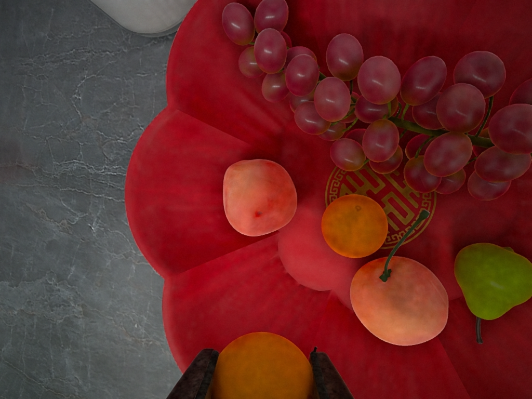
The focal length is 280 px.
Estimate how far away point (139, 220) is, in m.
0.143
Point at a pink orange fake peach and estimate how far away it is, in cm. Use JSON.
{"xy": [399, 294], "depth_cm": 11.9}
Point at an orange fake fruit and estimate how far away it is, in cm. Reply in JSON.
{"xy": [345, 228], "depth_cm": 13.0}
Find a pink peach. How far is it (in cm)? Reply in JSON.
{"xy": [265, 203], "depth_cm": 13.4}
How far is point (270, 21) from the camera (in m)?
0.122
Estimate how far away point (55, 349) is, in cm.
21.8
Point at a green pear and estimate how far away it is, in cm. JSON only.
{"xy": [496, 279], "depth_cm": 11.9}
